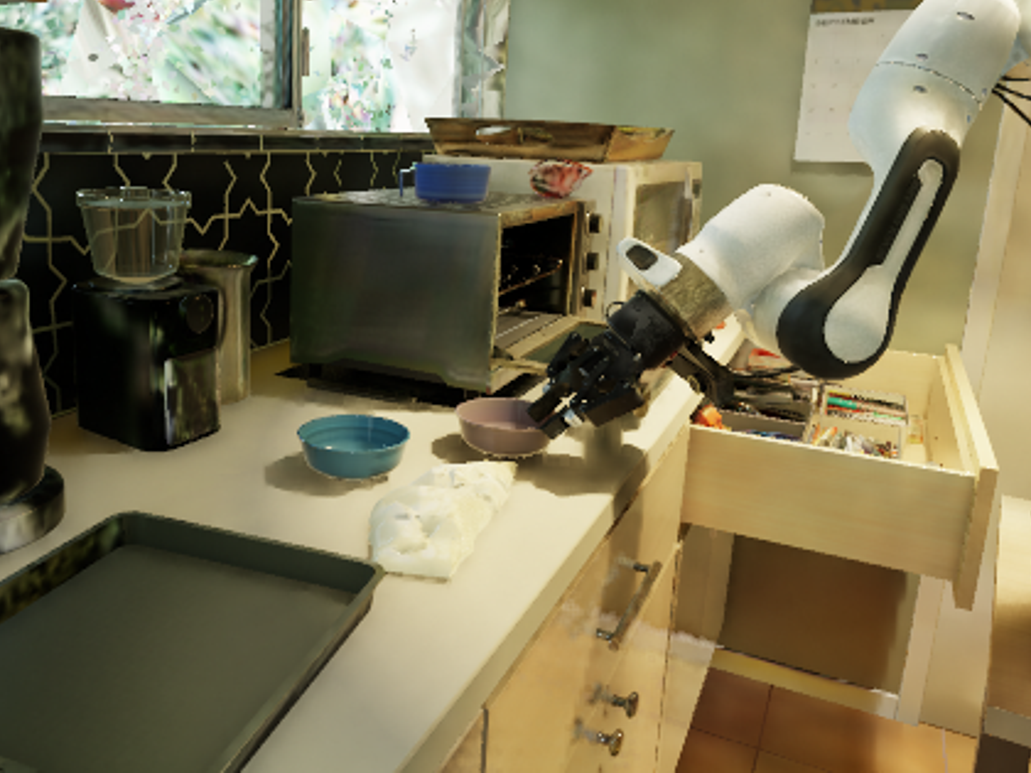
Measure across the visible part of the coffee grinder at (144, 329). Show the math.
True size ≈ 28.9 cm
Edges: (141, 186), (148, 451)
Size in pixels = √((148 - 141)² + (451 - 186)²) = 265 px
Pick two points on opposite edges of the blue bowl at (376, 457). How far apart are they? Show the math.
True size ≈ 10.3 cm
Edges: (302, 447), (405, 447)
Size in pixels = 405 - 302 = 103 px
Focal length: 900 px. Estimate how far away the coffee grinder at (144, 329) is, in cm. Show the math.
Distance from the camera = focal length × true size / size in pixels = 900 × 28.9 / 265 = 98.2 cm
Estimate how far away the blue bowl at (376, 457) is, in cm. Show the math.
Distance from the camera = focal length × true size / size in pixels = 900 × 10.3 / 103 = 90.0 cm
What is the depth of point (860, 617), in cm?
205.7
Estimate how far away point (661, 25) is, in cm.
201.9
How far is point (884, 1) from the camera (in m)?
1.801
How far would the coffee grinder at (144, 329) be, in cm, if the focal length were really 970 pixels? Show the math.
Distance from the camera = focal length × true size / size in pixels = 970 × 28.9 / 265 = 105.8 cm
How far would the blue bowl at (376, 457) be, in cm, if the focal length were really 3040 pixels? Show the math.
Distance from the camera = focal length × true size / size in pixels = 3040 × 10.3 / 103 = 304.0 cm
